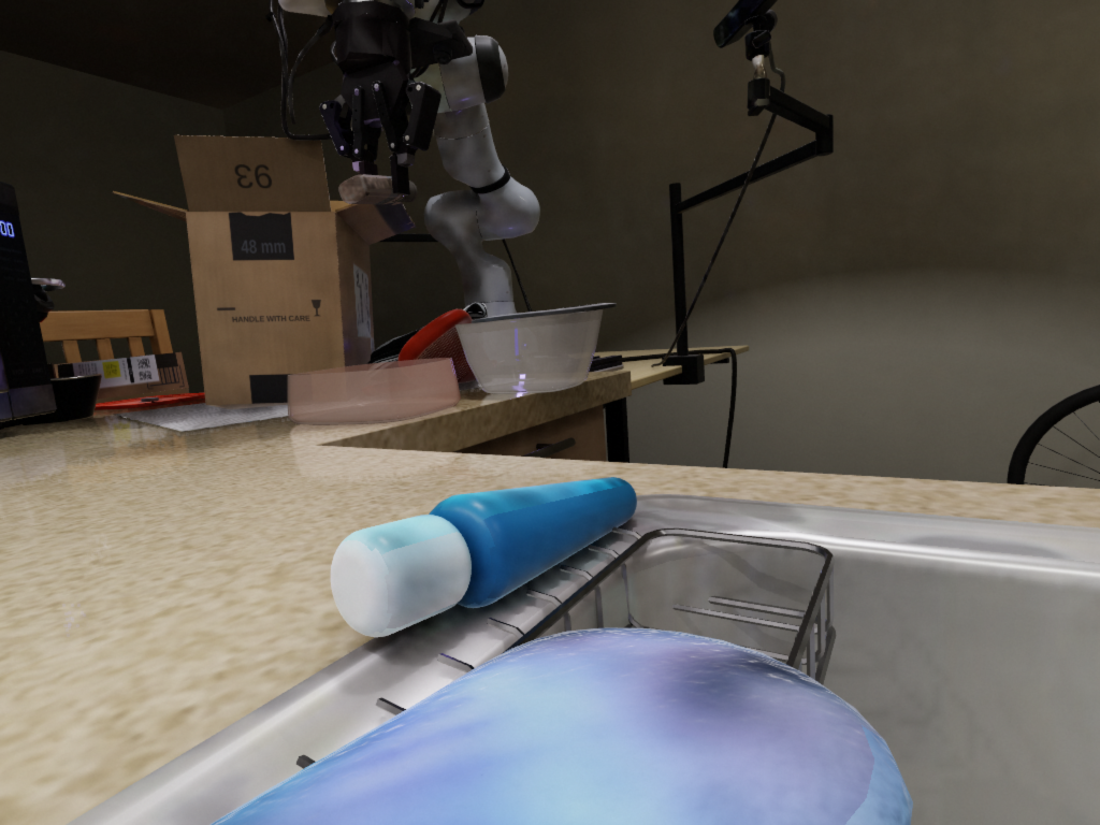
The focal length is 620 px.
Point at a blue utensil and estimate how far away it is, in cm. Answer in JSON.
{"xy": [407, 563], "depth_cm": 14.3}
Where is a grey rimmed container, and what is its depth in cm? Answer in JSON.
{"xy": [494, 365], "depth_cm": 73.6}
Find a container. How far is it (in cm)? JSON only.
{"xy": [317, 406], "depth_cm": 58.2}
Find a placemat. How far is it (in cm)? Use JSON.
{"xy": [212, 415], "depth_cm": 75.5}
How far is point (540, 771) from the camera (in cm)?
7.1
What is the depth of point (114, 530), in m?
0.283
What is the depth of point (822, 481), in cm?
27.6
